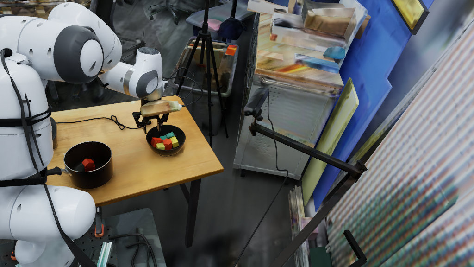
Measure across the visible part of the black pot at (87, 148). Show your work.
Physical size: about 18.2 cm
Edges: (75, 185), (92, 140)
Size in pixels = sqrt((92 - 75)^2 + (185 - 140)^2) = 48 px
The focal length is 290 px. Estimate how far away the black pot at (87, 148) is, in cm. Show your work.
Distance = focal length * physical size / size in pixels = 290 * 18.2 / 48 = 110.0 cm
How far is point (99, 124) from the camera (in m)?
1.374
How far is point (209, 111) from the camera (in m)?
1.968
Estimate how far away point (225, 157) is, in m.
2.385
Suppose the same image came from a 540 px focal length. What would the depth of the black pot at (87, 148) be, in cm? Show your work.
Distance = focal length * physical size / size in pixels = 540 * 18.2 / 48 = 204.8 cm
